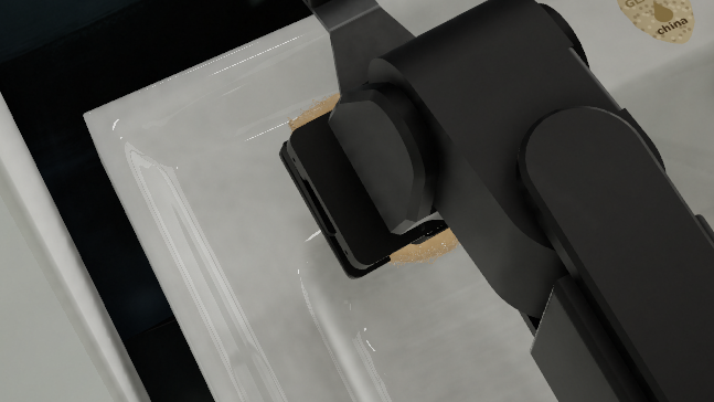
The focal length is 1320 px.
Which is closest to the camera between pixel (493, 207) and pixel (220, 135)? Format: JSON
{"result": "pixel (493, 207)"}

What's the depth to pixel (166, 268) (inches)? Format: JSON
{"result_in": 25.8}

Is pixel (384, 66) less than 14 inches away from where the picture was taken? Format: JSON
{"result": false}

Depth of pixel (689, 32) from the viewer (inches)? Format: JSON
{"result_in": 29.3}

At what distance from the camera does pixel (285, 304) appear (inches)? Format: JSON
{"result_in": 26.4}

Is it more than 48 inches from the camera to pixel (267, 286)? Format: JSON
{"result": false}

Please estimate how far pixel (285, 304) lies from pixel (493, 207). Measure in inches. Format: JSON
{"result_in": 10.0}

